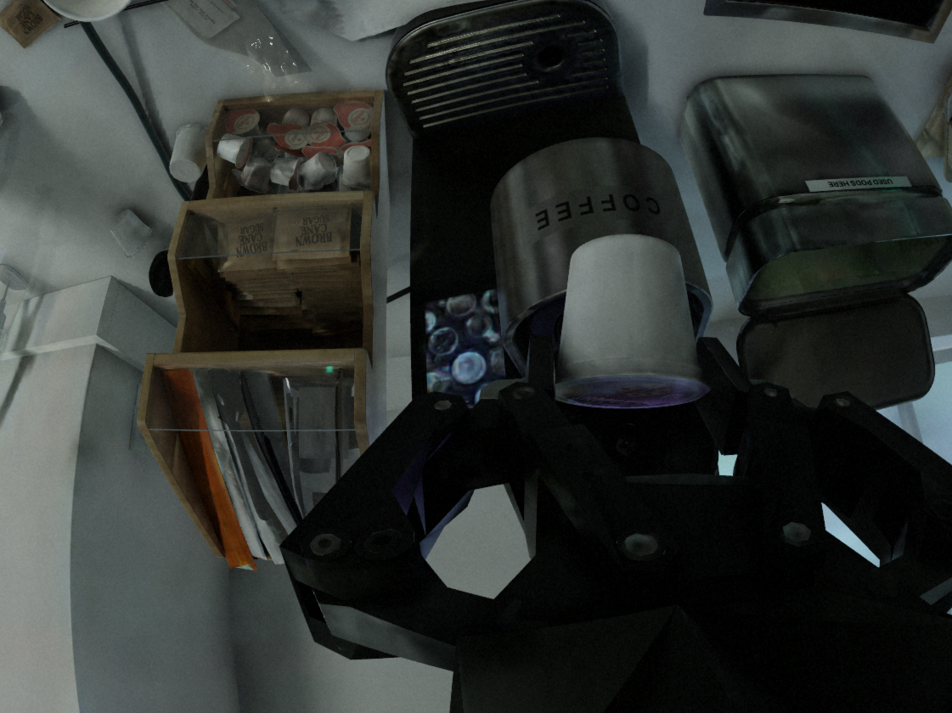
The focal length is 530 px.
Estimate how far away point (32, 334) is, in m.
0.598
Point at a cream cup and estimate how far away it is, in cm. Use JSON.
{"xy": [320, 172], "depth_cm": 45.5}
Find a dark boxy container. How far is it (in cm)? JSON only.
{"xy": [834, 267], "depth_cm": 47.5}
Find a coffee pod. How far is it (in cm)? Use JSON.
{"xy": [624, 294], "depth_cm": 14.5}
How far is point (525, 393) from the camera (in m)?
0.121
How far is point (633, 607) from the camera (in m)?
0.067
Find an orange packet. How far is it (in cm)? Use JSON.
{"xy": [228, 519], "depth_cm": 37.9}
